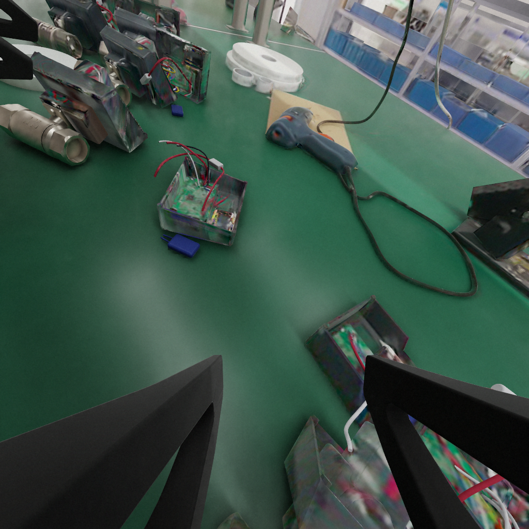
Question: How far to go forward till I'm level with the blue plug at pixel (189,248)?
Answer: 16.5 centimetres

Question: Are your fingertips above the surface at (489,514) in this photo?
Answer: yes

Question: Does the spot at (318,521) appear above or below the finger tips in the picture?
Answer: below

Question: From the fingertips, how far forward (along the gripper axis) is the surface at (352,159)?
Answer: 37.4 centimetres

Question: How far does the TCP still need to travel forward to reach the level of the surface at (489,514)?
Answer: 5.8 centimetres

